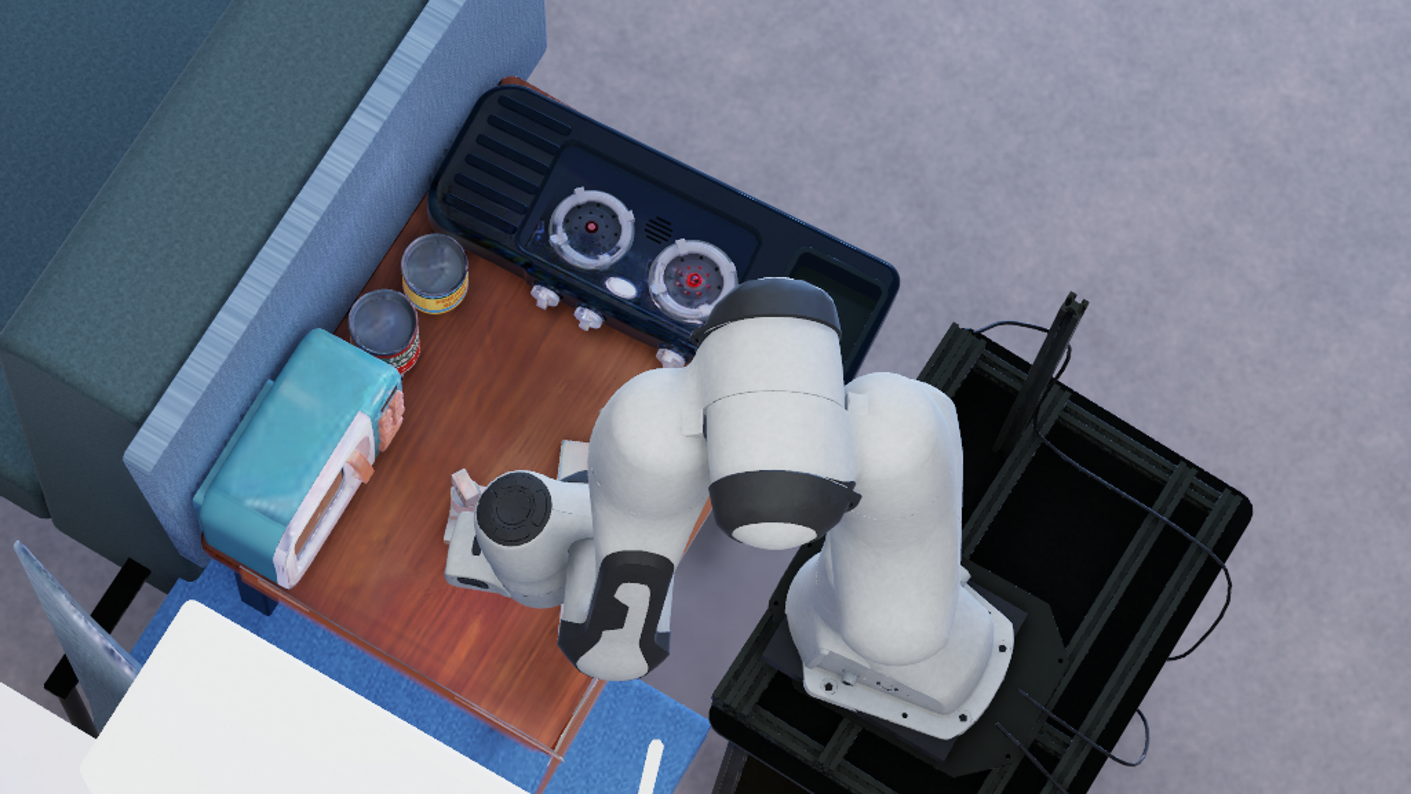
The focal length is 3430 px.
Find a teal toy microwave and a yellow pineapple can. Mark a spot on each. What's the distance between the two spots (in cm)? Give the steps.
Teal toy microwave: at (280, 448), depth ≈ 323.0 cm
Yellow pineapple can: at (431, 294), depth ≈ 338.7 cm
Gap in the image plane ≈ 19.9 cm
Depth gap = 338.7 − 323.0 = 15.7 cm
Straight-line distance = √(gap in the image plane² + depth gap²) = √(19.9² + 15.7²) = 25.3 cm
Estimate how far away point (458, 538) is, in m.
3.180
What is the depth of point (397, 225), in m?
3.447
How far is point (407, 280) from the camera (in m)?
3.391
